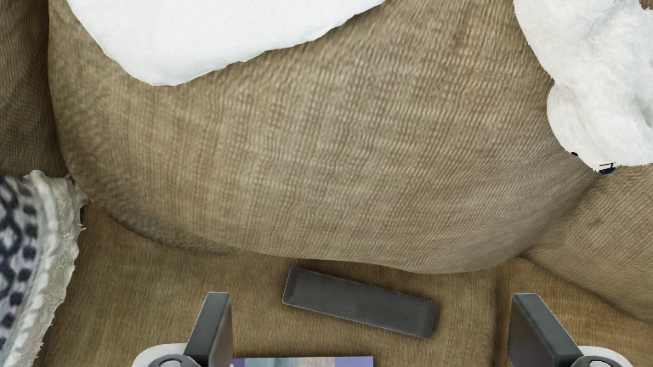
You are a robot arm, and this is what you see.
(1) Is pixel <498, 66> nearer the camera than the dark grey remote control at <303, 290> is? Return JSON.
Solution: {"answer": true}
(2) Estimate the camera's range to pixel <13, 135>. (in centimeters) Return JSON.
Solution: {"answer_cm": 56.2}
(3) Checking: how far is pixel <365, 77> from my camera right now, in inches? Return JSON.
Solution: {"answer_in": 17.2}
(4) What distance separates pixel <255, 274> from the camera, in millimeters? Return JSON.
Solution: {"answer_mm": 720}
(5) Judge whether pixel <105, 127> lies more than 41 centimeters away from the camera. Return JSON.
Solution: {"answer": true}
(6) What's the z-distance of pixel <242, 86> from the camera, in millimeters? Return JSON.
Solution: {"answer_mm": 451}
